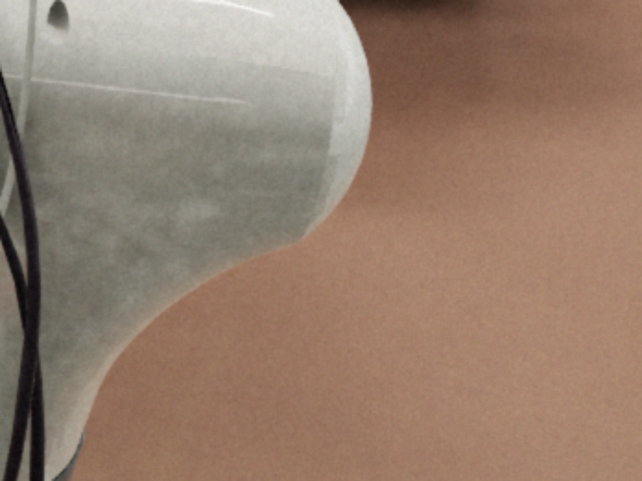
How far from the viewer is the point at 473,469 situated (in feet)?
7.489

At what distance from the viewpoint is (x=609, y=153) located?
247.6cm

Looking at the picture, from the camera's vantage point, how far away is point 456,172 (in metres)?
2.438

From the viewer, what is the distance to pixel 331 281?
2.357 m

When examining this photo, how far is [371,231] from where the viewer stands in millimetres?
2391

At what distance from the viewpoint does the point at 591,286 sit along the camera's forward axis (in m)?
2.397

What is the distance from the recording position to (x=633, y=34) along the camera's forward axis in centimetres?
255.3

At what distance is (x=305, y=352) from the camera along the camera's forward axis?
2.315 metres

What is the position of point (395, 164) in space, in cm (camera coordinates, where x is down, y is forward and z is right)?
(-3.5, 243.2, 3.5)

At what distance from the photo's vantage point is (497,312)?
2.368 metres
